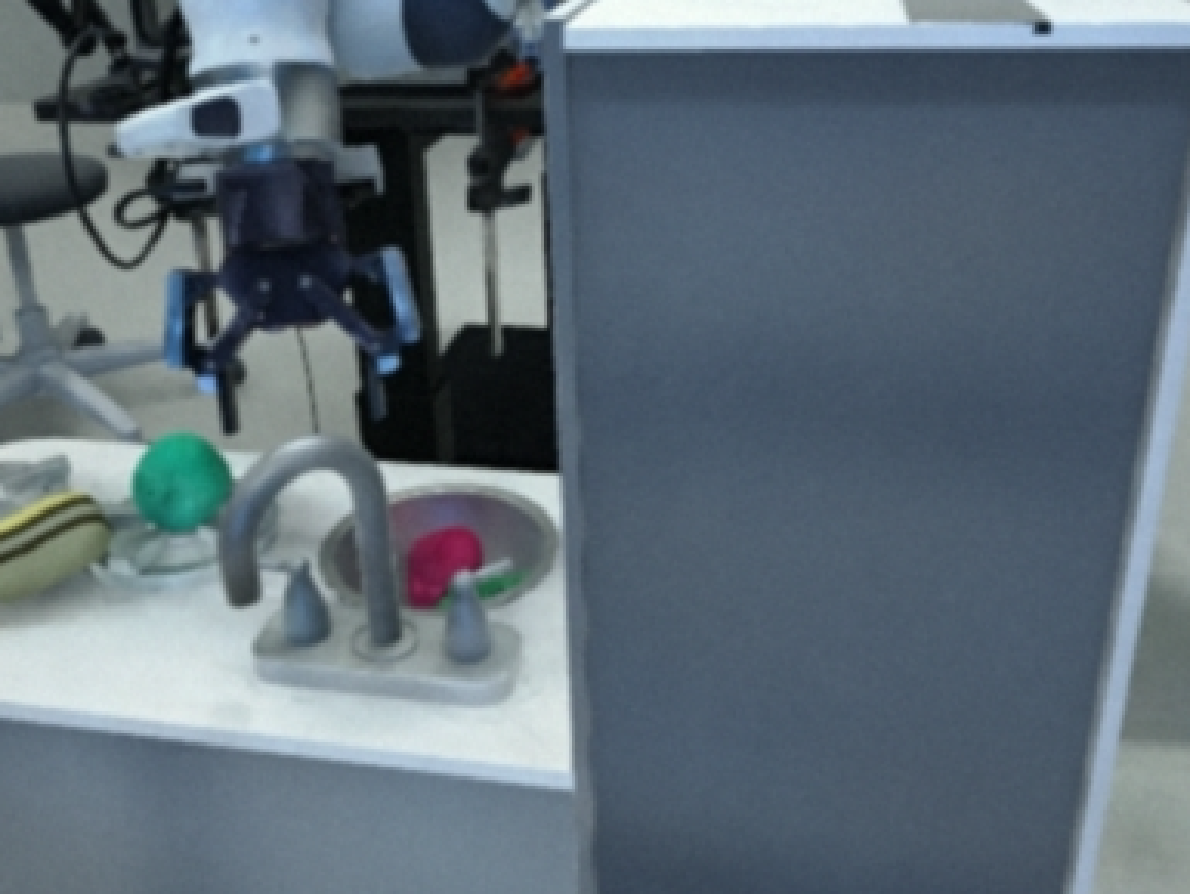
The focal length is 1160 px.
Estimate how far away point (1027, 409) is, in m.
0.49
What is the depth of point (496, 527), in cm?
85.9
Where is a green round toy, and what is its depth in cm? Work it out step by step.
Position in the image: (171, 502)
Opposite edges: (145, 516), (213, 448)
Size in the image = √((213 − 145)² + (516 − 448)²) = 96 px
Real size ≈ 6.2 cm
Depth = focal length × real size / size in the image = 1160 × 6.2 / 96 = 74.9 cm
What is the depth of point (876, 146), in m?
0.47
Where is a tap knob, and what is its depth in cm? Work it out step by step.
Position in the image: (304, 632)
Opposite edges: (285, 560), (312, 646)
Size in the image = √((312 − 285)² + (646 − 560)²) = 90 px
Real size ≈ 5.4 cm
Depth = focal length × real size / size in the image = 1160 × 5.4 / 90 = 69.6 cm
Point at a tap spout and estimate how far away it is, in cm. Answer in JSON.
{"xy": [245, 496], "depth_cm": 58.0}
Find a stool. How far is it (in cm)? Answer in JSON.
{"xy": [44, 180], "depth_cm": 176.2}
